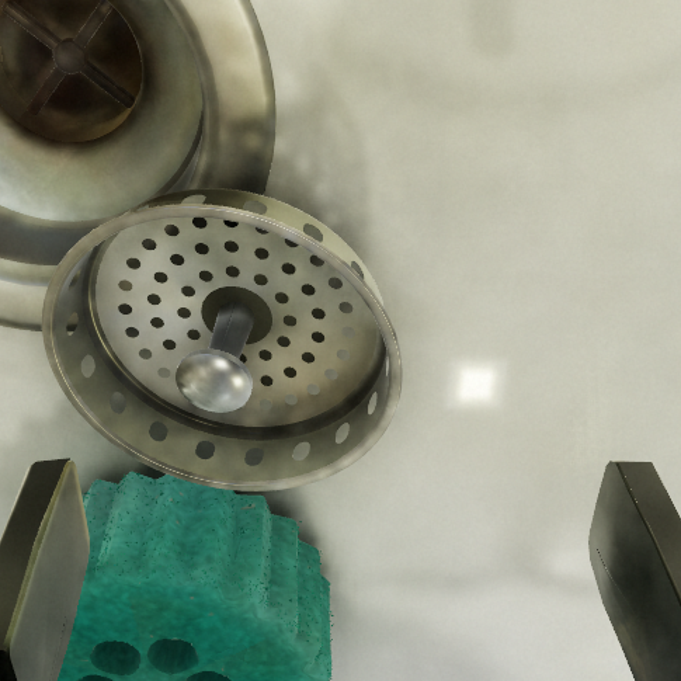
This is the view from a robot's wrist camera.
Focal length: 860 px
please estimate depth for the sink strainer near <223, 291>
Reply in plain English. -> Roughly 20.3 centimetres from the viewpoint.
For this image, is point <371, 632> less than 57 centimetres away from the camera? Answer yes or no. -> yes
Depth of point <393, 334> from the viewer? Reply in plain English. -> The depth is 18.1 centimetres.
